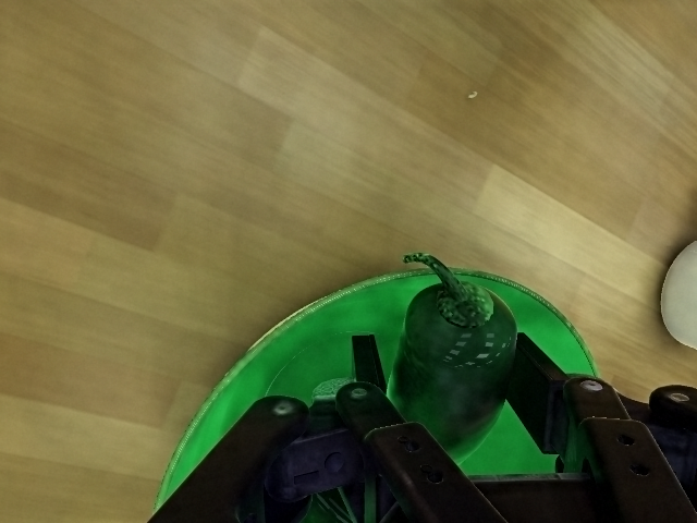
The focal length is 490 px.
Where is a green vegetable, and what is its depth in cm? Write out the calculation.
Pixel: (447, 342)
Edges: (396, 353), (512, 367)
Apparent span = sqrt((512 - 396)**2 + (367 - 353)**2) = 117 px
Physical span ~ 3.2 cm
Distance = focal length * physical span / apparent span = 490 * 3.2 / 117 = 13.4 cm
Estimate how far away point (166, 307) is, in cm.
18.0
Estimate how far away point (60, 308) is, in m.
0.17
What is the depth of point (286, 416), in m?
0.11
